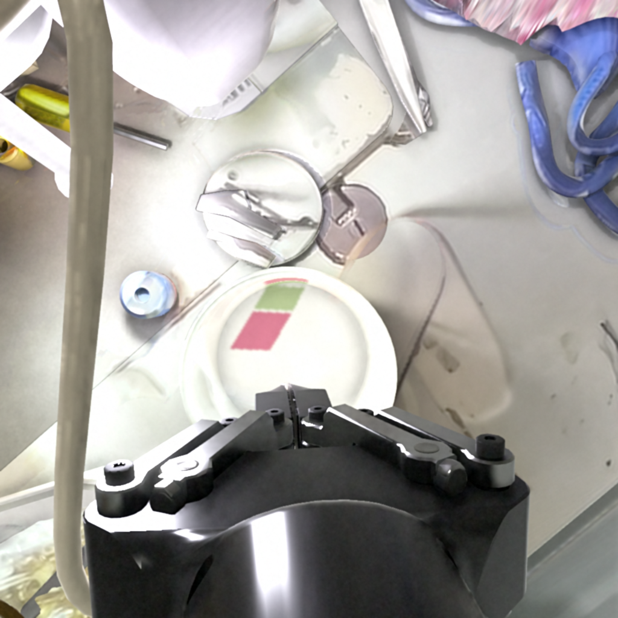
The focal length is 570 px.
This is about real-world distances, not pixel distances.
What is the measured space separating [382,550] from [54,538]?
0.142 meters

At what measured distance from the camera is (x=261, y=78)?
0.317m

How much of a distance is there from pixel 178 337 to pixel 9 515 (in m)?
0.140

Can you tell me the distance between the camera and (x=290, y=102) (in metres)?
0.318

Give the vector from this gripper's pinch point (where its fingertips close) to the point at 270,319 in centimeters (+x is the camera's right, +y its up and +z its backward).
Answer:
(-1.2, 2.6, -8.6)

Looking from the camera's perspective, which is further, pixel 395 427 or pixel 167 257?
pixel 167 257

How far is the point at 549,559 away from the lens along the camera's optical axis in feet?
1.395

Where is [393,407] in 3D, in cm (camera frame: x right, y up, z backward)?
(2.2, -2.6, -15.2)

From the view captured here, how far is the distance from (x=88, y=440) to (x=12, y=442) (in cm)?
4.3

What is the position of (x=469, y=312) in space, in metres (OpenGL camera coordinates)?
(0.091, -0.002, -0.324)

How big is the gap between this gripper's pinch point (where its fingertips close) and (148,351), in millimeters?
122

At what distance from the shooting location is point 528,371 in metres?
0.326

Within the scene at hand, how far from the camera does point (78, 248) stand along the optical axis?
4.83 inches

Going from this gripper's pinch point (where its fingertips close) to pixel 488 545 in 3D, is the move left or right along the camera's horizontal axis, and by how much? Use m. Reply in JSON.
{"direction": "right", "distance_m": 0.043}

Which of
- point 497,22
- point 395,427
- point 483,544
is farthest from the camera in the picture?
point 497,22

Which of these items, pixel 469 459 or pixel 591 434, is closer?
pixel 469 459

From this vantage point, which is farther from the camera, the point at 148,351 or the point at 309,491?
the point at 148,351

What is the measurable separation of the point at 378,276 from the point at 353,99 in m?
0.099

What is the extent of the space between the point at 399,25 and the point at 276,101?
0.263 ft

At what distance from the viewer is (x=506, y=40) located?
1.042 ft

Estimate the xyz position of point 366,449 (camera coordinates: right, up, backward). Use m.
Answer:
(0.014, -0.035, -0.142)

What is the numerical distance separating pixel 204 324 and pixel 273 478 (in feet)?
0.486

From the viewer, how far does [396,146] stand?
320 millimetres

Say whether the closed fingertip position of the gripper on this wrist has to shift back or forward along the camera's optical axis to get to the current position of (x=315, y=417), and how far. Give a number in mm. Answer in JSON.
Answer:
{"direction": "back", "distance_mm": 73}

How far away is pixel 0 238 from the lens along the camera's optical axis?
0.321 meters

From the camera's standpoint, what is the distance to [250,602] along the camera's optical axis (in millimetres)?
73

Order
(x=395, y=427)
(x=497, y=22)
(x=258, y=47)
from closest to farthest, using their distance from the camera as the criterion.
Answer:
(x=395, y=427), (x=258, y=47), (x=497, y=22)
